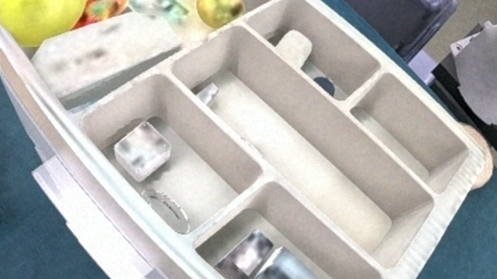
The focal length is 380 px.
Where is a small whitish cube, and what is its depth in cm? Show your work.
Location: (132, 156)
Endpoints: (124, 168), (160, 134)
Span in the image = √((160 - 124)² + (168 - 134)²) = 50 px
Real span ≈ 1.9 cm
Distance = focal length · real span / span in the image = 380 · 1.9 / 50 = 14.4 cm
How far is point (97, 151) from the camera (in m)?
0.113
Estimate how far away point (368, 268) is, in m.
0.117
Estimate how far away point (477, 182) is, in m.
0.409
